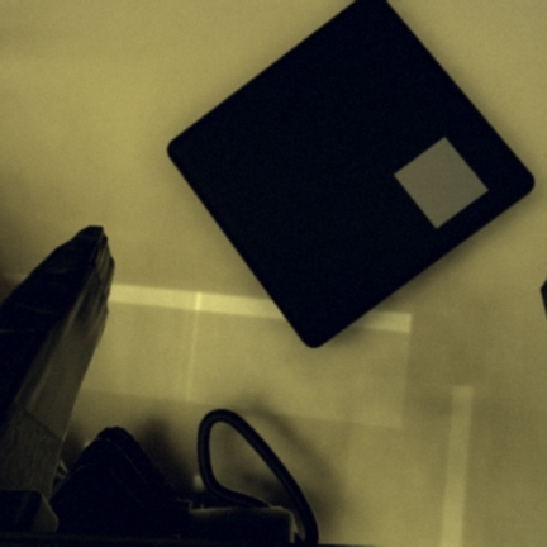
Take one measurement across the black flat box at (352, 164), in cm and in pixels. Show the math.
Physical span ≈ 9.8 cm
Edge pixels: (237, 251), (458, 85)
Span in pixels = √((458 - 237)² + (251 - 85)²) = 276 px
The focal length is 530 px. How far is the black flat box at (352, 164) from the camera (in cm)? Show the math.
Depth = focal length · physical span / span in pixels = 530 · 9.8 / 276 = 18.8 cm
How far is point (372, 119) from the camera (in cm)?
18.8
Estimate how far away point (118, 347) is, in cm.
20.8
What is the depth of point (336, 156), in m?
0.189
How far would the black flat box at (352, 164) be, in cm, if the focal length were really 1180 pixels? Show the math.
Depth = focal length · physical span / span in pixels = 1180 · 9.8 / 276 = 41.9 cm
